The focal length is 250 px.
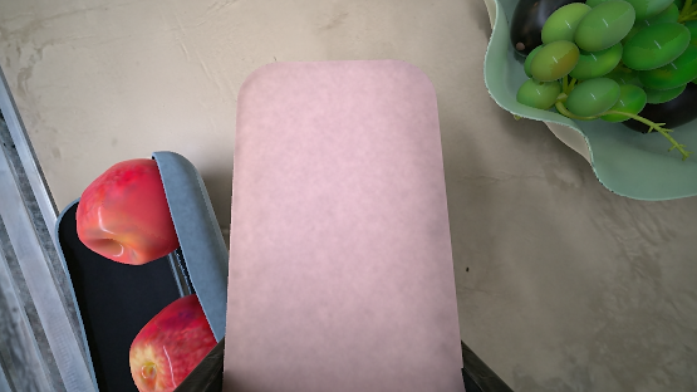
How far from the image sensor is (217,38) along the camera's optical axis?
0.193 metres

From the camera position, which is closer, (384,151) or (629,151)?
(384,151)

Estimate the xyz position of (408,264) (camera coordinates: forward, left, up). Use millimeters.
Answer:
(77, -17, -20)

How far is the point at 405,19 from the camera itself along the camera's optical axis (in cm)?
20.1

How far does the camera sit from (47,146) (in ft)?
0.591

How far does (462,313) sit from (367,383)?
14.0 cm

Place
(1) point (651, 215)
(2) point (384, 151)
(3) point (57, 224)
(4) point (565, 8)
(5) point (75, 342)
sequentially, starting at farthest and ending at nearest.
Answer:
1. (1) point (651, 215)
2. (5) point (75, 342)
3. (3) point (57, 224)
4. (4) point (565, 8)
5. (2) point (384, 151)

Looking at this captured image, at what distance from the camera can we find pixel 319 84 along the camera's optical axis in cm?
8.4

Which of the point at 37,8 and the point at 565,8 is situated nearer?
the point at 565,8

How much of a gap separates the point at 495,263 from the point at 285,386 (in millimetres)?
170

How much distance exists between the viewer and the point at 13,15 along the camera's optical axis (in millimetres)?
186

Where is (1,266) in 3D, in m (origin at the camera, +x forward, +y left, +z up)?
(0.174, 0.268, -0.054)

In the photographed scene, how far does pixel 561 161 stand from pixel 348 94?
0.633 feet

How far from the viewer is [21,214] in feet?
0.582

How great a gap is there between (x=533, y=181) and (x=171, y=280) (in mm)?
275

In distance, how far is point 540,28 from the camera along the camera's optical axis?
15.9cm

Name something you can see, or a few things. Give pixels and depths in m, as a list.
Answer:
- pink case (348,226): 0.077 m
- red apple (133,196): 0.119 m

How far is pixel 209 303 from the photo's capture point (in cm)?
12.5
